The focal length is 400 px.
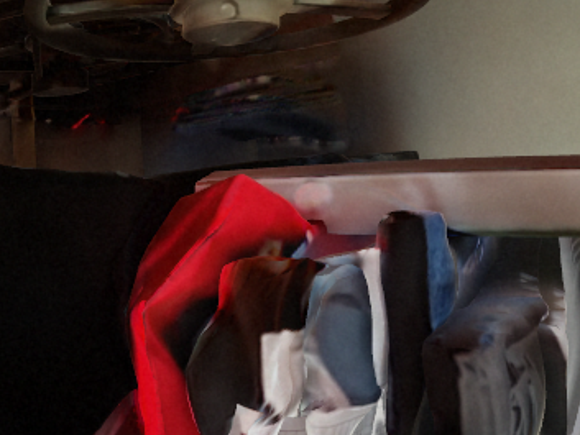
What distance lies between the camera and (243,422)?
138 mm

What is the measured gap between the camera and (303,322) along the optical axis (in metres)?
0.147

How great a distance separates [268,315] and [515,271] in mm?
139

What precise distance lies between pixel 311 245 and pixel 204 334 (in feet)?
0.214

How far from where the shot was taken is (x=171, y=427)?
5.59 inches

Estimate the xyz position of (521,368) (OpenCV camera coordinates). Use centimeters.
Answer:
(8.0, 5.3, 11.8)

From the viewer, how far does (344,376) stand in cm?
13.4

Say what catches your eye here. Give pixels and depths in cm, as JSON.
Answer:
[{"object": "folded blue-grey garment", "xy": [329, 381], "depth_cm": 13.4}, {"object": "crumpled grey fabric", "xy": [498, 406], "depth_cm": 11.0}]

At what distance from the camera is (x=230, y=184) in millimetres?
178

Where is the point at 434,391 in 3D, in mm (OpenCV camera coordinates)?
(49, 60, 123)

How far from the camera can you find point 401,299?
0.450 ft

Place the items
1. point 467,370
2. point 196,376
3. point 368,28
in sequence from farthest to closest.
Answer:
point 368,28 → point 196,376 → point 467,370

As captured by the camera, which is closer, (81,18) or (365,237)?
(365,237)

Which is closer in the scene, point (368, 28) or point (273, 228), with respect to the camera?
point (273, 228)

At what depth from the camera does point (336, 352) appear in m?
0.137

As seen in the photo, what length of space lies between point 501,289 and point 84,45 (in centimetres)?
40.2

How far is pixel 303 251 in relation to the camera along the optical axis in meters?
0.179

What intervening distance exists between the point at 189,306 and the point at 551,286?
169mm
